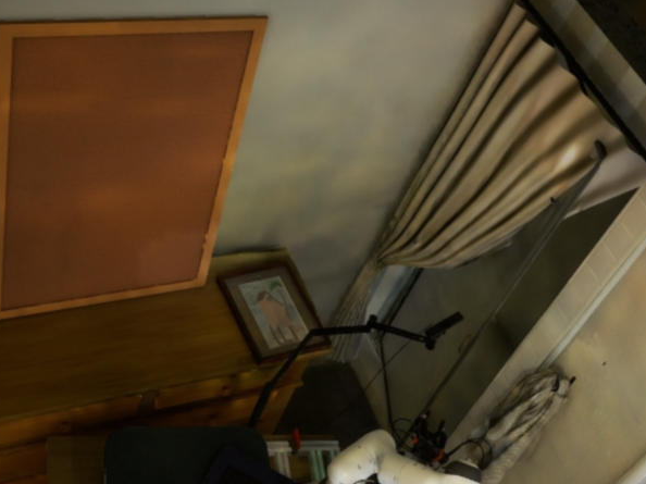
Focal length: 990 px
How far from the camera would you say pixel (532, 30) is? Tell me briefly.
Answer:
Roughly 3.11m.
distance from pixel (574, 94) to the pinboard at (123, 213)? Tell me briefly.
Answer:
Around 1.47m.
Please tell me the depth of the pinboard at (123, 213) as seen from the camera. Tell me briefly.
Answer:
Looks like 3.19m.
